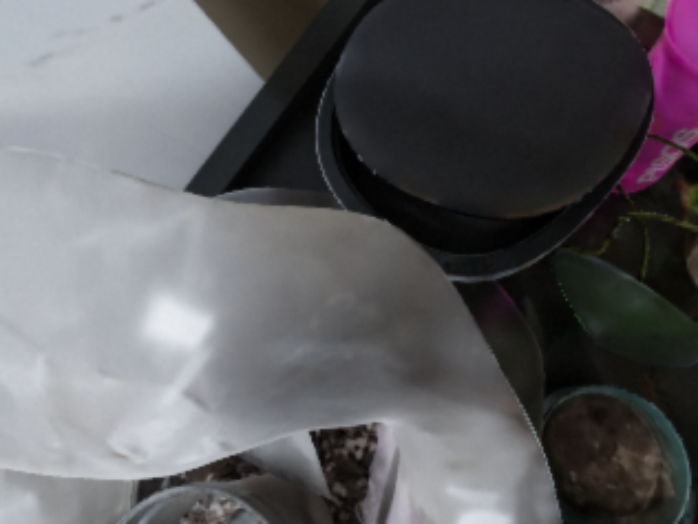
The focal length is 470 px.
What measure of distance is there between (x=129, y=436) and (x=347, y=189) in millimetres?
161

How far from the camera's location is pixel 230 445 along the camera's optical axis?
151mm

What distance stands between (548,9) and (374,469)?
283 millimetres

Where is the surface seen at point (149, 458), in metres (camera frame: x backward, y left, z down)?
(-0.146, 0.054, 0.054)

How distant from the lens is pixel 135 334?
131 mm

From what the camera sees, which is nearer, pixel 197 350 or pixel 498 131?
pixel 197 350

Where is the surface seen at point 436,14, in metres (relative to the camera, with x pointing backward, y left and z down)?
(-0.254, -0.052, -0.143)

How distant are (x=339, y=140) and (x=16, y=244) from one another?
17.6 cm

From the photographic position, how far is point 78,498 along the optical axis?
0.890 feet

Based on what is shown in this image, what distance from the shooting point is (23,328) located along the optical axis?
0.453 feet

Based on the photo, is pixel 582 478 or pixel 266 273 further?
pixel 582 478

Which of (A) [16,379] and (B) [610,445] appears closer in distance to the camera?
(A) [16,379]

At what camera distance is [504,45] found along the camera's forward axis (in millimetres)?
243

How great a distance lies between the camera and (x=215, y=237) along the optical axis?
0.419 ft

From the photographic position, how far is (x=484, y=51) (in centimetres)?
24.6

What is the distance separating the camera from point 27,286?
0.445ft

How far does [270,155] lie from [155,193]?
0.365 metres
